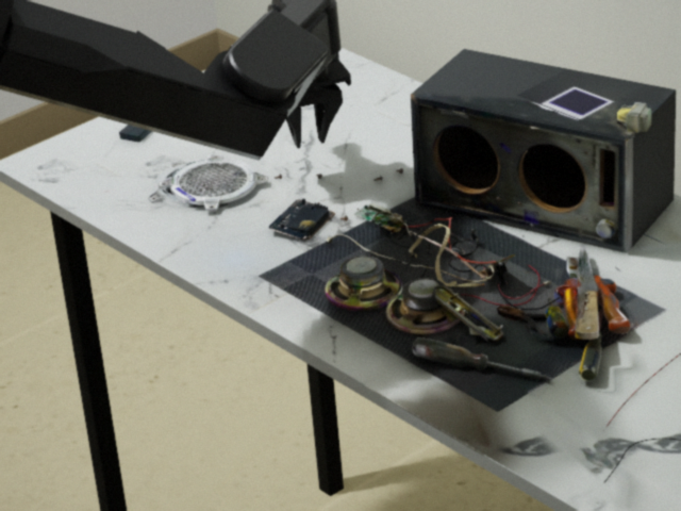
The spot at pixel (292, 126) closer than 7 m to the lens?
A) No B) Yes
B
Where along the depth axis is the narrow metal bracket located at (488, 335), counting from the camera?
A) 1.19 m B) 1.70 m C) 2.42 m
C
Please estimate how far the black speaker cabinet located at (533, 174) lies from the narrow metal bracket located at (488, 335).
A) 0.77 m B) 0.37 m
B
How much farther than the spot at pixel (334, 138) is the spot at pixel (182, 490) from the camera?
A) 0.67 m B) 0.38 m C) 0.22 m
A
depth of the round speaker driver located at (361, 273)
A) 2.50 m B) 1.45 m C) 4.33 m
A
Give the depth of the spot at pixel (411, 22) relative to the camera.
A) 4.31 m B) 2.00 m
A
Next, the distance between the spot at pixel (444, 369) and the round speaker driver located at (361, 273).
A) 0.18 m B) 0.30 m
A
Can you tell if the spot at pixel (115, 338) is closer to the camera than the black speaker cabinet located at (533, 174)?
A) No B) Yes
A
